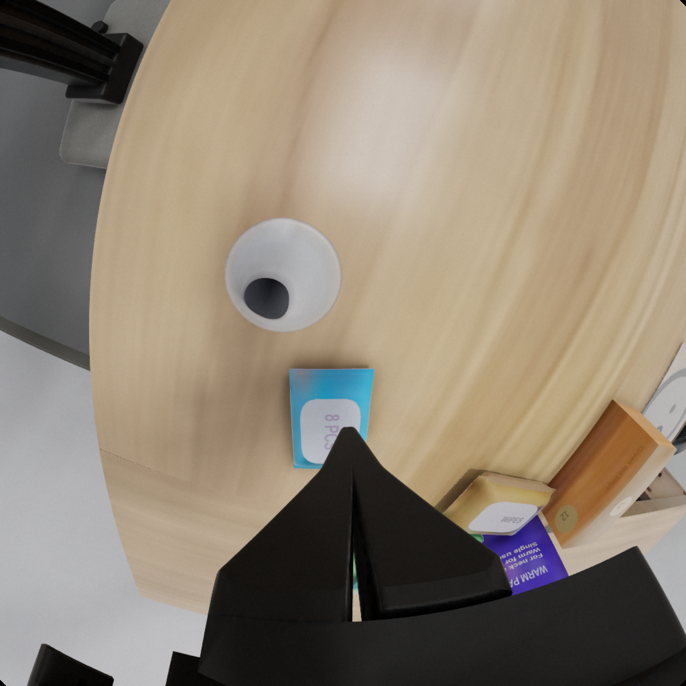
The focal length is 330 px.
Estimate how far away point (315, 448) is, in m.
0.22
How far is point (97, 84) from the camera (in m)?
0.39
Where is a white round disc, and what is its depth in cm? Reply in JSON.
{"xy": [275, 258], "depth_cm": 17.8}
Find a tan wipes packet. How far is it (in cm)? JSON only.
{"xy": [504, 507], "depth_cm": 25.7}
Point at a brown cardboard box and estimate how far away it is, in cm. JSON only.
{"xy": [578, 518], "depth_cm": 23.9}
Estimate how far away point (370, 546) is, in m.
0.05
